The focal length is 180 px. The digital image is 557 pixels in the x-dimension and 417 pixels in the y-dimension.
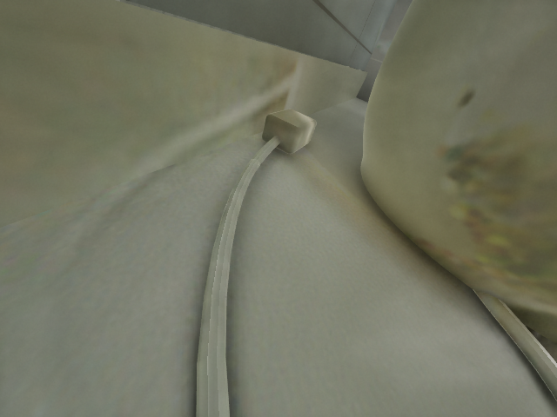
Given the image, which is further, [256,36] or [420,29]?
[256,36]

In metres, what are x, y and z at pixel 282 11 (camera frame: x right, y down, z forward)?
(0.002, -0.117, 0.109)

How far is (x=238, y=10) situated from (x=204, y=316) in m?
0.124

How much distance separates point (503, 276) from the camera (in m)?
0.062

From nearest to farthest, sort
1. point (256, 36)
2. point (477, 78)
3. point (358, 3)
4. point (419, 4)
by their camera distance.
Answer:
point (477, 78) → point (419, 4) → point (256, 36) → point (358, 3)

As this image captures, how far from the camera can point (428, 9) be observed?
6.2cm

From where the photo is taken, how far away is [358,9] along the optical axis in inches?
8.01

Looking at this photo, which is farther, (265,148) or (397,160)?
(265,148)

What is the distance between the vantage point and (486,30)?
0.046 m

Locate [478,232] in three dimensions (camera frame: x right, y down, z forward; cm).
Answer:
(6.4, 0.8, 5.9)

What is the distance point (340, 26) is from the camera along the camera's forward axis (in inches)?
7.37

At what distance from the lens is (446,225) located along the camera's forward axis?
67 mm

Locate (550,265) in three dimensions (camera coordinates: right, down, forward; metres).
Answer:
(0.073, 0.015, 0.049)

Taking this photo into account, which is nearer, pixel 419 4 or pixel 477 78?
pixel 477 78

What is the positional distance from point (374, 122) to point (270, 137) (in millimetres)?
61

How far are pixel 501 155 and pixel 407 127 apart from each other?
2.8 cm

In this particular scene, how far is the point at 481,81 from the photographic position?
0.156ft

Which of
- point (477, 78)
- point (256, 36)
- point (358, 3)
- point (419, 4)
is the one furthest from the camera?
point (358, 3)

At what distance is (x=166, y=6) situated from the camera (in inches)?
2.46

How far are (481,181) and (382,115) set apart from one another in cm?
4.6

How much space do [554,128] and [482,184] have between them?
0.65 inches

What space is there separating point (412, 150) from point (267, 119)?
0.268ft

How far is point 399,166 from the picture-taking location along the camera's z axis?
76 millimetres
